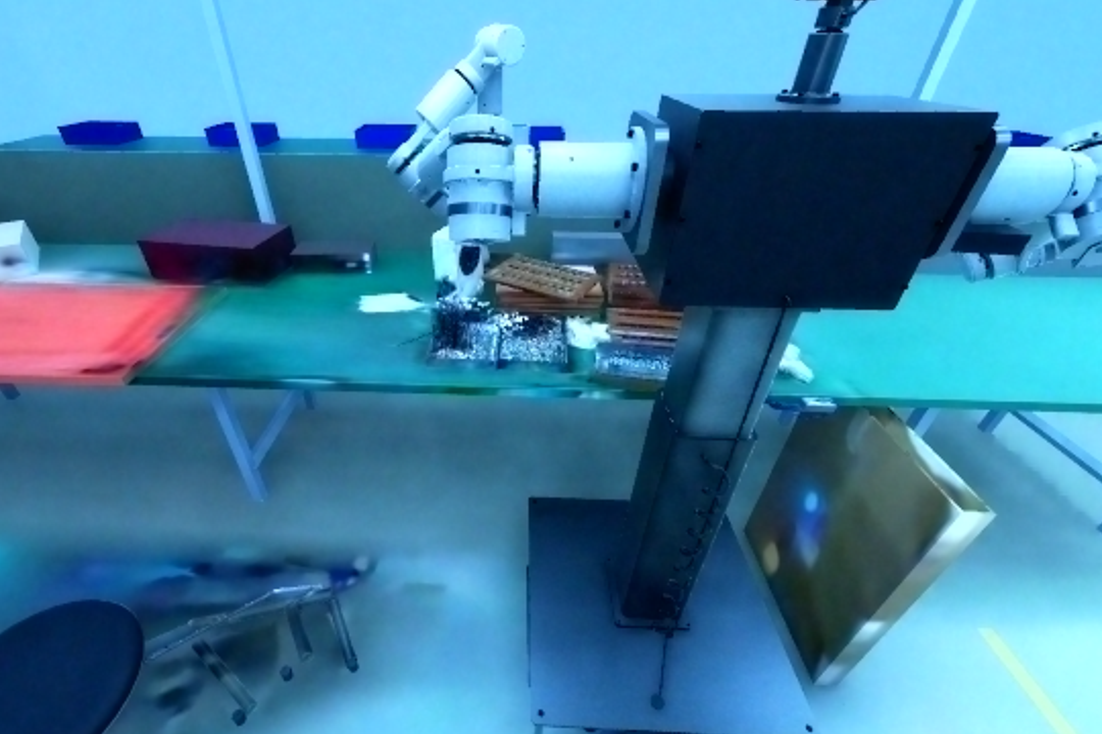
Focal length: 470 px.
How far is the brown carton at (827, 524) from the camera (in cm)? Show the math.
Real size ≈ 47.7 cm
Opposite edges: (771, 472), (912, 603)
Size in pixels = √((912 − 771)² + (603 − 472)²) = 192 px
Depth = focal length × real size / size in pixels = 470 × 47.7 / 192 = 116.8 cm
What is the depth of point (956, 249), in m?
0.617
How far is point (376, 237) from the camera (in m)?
1.805
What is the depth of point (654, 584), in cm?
102.5
